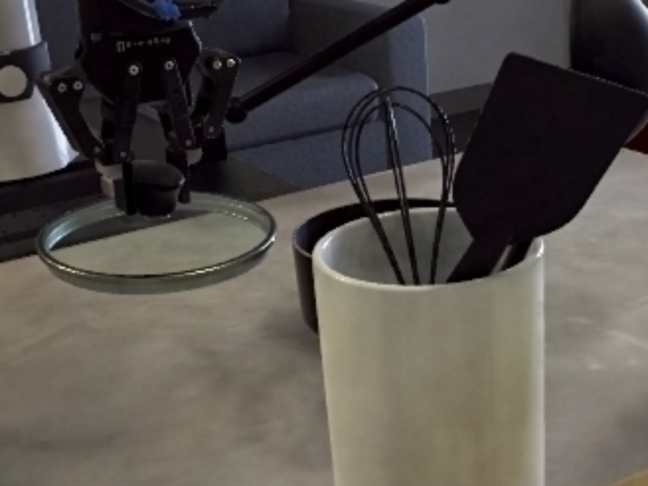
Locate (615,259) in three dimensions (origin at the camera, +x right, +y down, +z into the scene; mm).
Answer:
(270, 15, 1026)

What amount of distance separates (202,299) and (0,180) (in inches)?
15.62

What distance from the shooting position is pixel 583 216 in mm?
1144

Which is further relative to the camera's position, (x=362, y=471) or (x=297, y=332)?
(x=297, y=332)

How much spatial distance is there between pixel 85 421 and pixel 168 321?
0.577 feet

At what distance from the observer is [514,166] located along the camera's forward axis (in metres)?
0.50

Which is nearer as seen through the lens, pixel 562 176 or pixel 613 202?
pixel 562 176

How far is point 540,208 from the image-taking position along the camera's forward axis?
0.52 metres

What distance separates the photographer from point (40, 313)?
3.352 feet

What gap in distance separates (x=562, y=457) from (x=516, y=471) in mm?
145

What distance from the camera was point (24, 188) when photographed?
51.28 inches

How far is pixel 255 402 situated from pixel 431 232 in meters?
0.25

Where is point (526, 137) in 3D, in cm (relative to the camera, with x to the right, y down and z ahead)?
(8.9, -4.6, 49.2)

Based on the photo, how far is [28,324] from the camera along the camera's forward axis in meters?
1.00

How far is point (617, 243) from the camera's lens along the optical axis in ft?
3.49

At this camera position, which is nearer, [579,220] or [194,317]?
[194,317]

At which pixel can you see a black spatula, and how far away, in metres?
[522, 162], 0.500 metres

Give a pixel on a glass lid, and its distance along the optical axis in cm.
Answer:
(157, 238), 76.3 cm

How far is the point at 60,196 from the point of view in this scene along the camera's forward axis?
1325 millimetres
